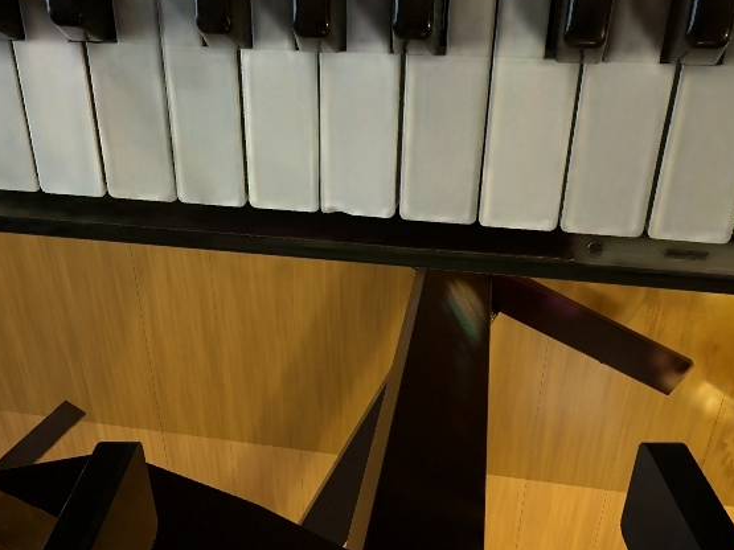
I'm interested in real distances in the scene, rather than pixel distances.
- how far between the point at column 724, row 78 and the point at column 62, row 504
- about 375 millimeters
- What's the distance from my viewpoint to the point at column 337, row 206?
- about 206 millimeters
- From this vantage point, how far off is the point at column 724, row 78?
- about 173 millimeters
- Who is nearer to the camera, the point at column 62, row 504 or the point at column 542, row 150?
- the point at column 542, row 150
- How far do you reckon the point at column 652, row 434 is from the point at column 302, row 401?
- about 597 millimeters
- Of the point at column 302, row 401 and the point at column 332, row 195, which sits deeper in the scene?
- the point at column 302, row 401
